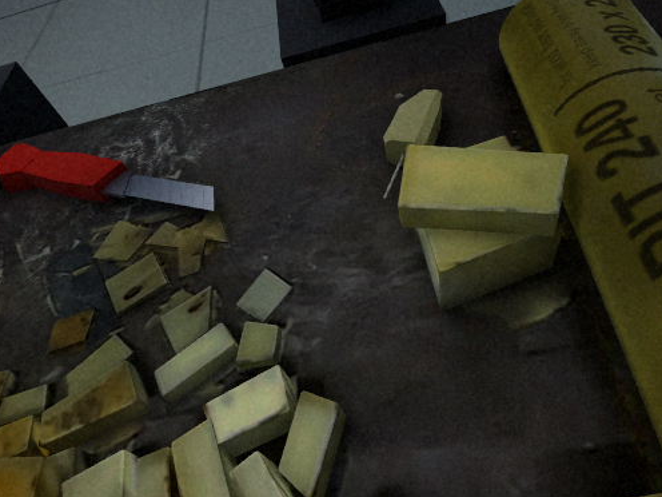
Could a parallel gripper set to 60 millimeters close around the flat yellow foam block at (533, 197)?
yes
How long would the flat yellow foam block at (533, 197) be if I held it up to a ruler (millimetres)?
approx. 66 millimeters
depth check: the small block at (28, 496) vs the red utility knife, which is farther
the red utility knife
